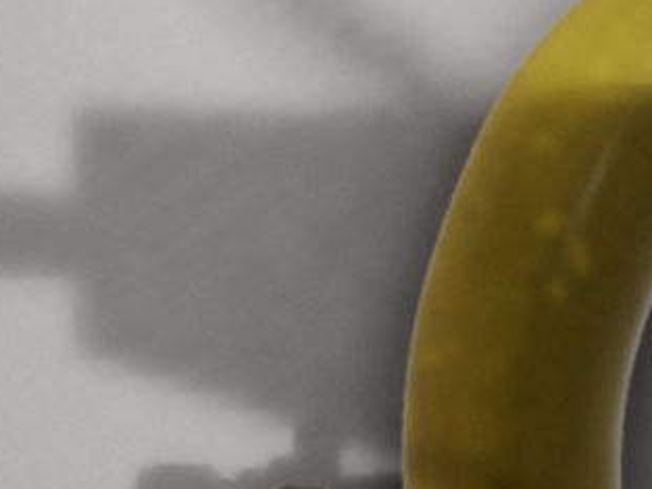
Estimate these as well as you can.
I need the actual distance from the yellow banana at pixel (584, 271) to the point at (469, 394), not the on-screen one. (in inches) Reply in plain English.
Around 1 in.

Say which is nearer to the lens: the point at (317, 252) or the point at (617, 184). Reply in plain English.
The point at (617, 184), it seems.

How distant is the point at (617, 184) from the point at (55, 425)? (in inches) Reply in plain English.
Best guess: 4 in.

Report the depth value at the yellow banana at pixel (584, 271). (in inches) Reply in plain English.
7 in, roughly.

Could you tell me how far apart the point at (650, 477) and the point at (461, 234) really are? (in inches) Reply in plain English.
3 in or so.

How far does the camera sit from the point at (461, 234)? (in inches) Reply in plain English.
Looks like 8 in.

Depth reading at the point at (469, 394)? (in inches) Reply in plain English.
Depth: 8 in.

What's the camera's distance to the point at (269, 444)? (in inches) Reply in plain English.
Approximately 9 in.

